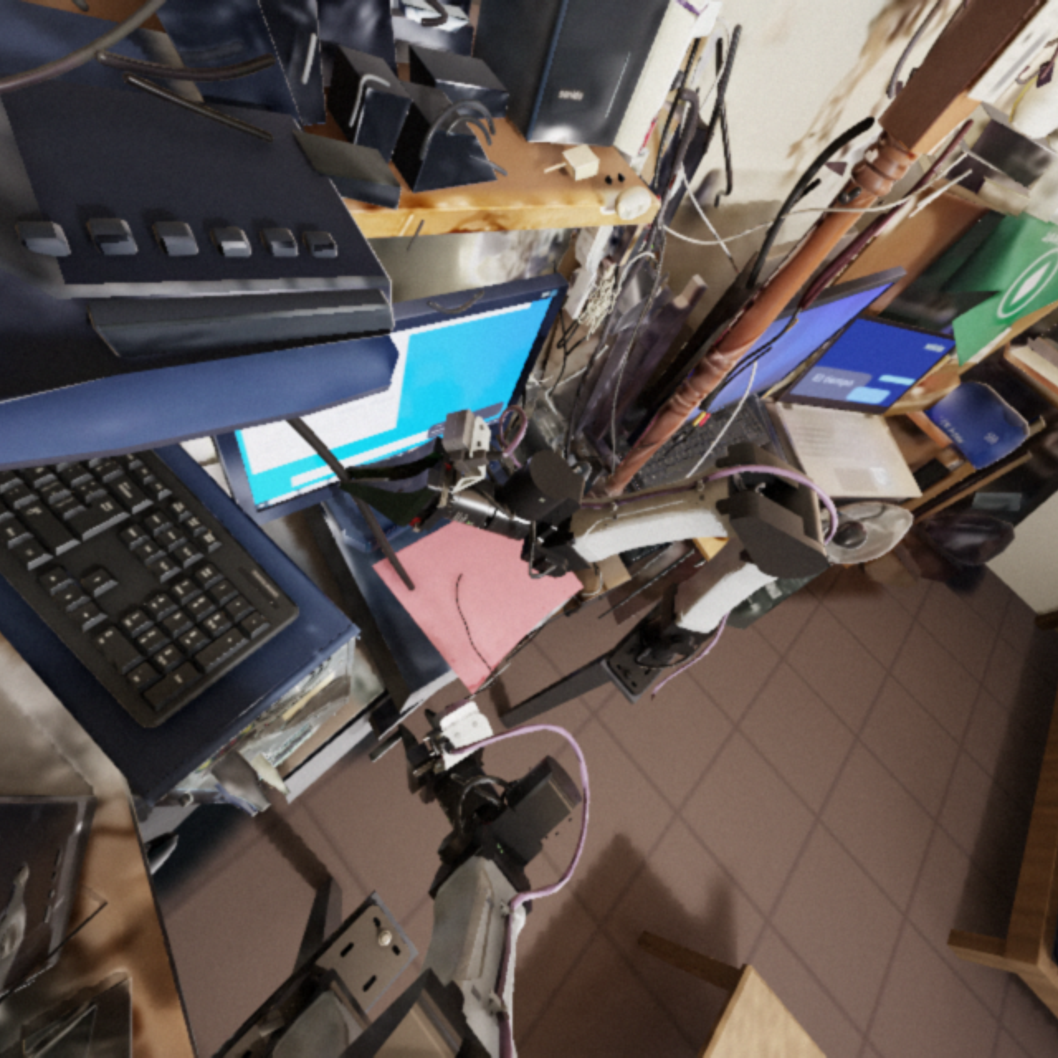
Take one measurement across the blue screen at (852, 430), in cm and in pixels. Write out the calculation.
Real span ≈ 45.0 cm
Edge pixels: (838, 497), (878, 317)
Span in pixels = sqrt((878 - 838)^2 + (497 - 317)^2) = 184 px
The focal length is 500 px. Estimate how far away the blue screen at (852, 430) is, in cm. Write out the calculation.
Depth = focal length * real span / span in pixels = 500 * 45.0 / 184 = 122.3 cm
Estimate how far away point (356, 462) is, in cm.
69.1
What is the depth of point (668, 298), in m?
0.851
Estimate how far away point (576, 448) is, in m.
1.231
